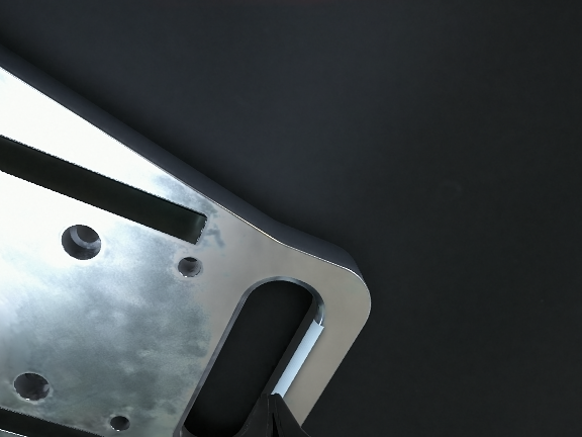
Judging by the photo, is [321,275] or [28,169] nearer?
[28,169]

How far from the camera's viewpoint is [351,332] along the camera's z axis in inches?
7.49

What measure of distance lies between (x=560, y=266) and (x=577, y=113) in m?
0.065

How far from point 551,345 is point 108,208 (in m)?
0.204

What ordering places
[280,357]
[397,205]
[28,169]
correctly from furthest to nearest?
[280,357], [397,205], [28,169]

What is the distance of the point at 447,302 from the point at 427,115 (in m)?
0.084

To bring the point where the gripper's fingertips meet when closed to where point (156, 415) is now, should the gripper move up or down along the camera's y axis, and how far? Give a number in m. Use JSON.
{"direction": "down", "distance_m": 0.020}

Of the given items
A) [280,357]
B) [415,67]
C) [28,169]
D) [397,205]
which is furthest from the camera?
[280,357]

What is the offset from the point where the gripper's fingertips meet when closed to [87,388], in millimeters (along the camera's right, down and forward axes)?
(-76, 6, 33)

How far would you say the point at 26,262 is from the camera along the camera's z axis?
16.4 centimetres

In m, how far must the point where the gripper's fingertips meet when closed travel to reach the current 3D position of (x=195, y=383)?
0.050

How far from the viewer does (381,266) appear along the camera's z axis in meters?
0.204

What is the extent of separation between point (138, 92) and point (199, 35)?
29 millimetres

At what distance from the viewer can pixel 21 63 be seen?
15.2cm

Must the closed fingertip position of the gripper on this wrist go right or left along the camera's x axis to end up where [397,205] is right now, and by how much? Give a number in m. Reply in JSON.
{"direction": "right", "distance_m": 0.049}

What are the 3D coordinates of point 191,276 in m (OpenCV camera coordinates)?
(-0.037, 0.021, 0.174)

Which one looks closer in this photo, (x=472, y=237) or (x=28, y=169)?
(x=28, y=169)

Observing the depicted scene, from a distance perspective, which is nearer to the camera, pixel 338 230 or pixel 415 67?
pixel 415 67

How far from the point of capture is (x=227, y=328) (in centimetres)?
18.4

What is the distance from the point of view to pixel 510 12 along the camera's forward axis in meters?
0.170

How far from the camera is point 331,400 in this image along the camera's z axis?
0.752 feet

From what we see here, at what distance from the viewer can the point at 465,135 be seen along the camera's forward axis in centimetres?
18.5

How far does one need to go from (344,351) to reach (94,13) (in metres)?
0.154

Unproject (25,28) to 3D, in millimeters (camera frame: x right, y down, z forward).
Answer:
(-89, -63, 154)

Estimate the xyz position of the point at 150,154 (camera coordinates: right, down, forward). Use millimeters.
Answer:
(-48, -22, 160)

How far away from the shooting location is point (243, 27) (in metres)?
0.162

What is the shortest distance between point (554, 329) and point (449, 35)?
14.1 cm
